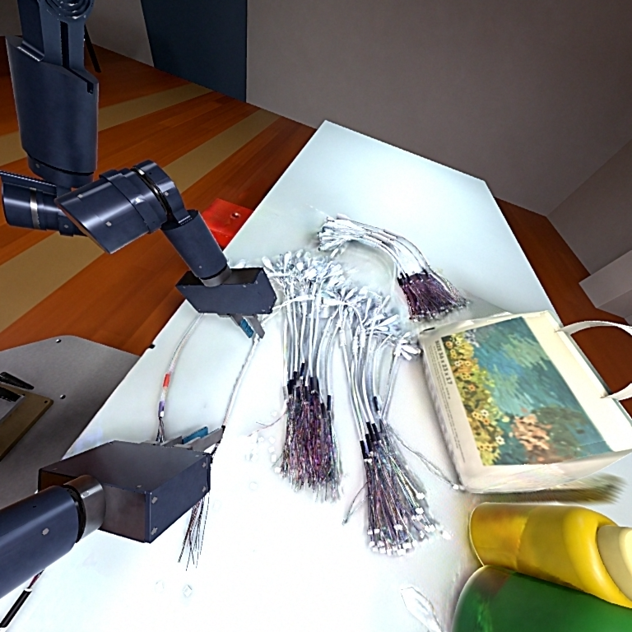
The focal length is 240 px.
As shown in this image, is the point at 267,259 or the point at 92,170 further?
the point at 267,259

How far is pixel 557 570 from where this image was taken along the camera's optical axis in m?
0.30

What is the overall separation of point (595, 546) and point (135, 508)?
0.51 m

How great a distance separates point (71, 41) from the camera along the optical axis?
30.7 cm

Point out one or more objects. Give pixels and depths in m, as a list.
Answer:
- bag (542, 409): 0.418 m
- wire harness (332, 271): 0.708 m
- yellow bottle (541, 553): 0.322 m

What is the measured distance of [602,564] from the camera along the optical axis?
279 millimetres

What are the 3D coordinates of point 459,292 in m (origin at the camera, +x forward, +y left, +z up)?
(0.832, -0.498, 0.081)

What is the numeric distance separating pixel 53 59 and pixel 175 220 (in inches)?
9.38

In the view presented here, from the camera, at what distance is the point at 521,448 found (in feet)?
1.34

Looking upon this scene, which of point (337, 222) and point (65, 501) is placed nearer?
point (65, 501)

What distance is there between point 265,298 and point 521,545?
53.0 cm

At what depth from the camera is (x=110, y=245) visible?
26.9 cm

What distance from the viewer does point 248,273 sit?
0.40 m

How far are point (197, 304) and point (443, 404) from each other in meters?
0.56

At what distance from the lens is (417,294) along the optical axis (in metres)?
0.73

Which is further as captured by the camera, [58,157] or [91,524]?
[58,157]

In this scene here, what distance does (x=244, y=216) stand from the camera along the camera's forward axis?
123.7cm

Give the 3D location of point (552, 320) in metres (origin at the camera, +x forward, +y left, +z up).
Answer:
(0.475, -0.468, -0.009)
